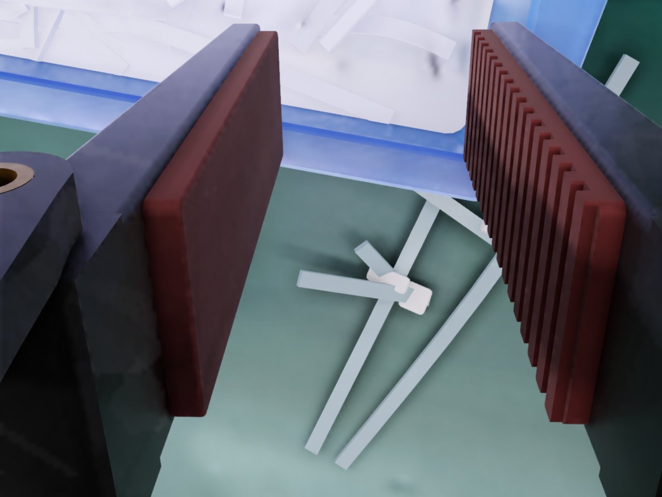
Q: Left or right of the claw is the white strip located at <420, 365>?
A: Right
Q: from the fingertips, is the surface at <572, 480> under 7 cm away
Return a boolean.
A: False
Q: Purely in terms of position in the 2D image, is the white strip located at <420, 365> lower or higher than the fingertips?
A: Lower
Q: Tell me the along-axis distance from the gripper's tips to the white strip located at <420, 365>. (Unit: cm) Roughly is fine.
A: Roughly 7 cm
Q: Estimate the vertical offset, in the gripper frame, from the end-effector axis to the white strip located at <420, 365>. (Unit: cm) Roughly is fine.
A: Down by 11 cm
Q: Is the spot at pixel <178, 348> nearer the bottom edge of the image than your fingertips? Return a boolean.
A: True
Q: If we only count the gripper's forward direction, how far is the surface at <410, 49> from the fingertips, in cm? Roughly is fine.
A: Roughly 6 cm
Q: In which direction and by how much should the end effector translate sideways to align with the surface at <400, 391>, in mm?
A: Right by 12 mm
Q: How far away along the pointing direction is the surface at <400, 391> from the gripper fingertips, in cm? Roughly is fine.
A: Roughly 7 cm
